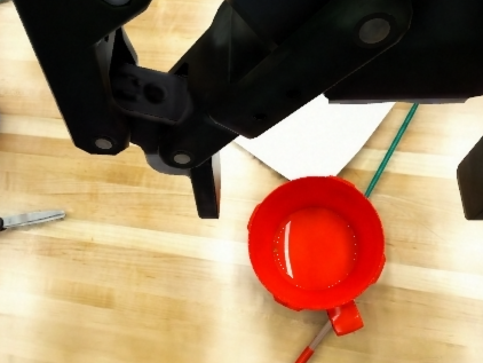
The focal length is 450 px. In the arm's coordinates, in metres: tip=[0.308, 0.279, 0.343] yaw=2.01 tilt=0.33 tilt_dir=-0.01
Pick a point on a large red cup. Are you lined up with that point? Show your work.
Large red cup: pixel (323, 226)
Going straight down, the gripper lands at: (318, 262)
Offset right in the image ≈ 0.005 m
Offset up in the image ≈ 0.043 m
Image right, in the arm's axes = (cos(yaw), sin(yaw)) = (cos(2.01), sin(2.01)) = (-0.425, 0.905)
Image up, in the arm's axes = (-sin(yaw), cos(yaw)) = (-0.905, -0.425)
Move = offset right × image right + offset up × image up = 0.005 × (-0.425, 0.905) + 0.043 × (-0.905, -0.425) = (-0.041, -0.014) m
New position = tip + move = (0.308, 0.279) + (-0.041, -0.014) = (0.267, 0.265) m
Distance to move = √((-0.041)² + (-0.014)²) = 0.043 m
Lined up (within 0.02 m)? 0.043 ≥ 0.02, so no
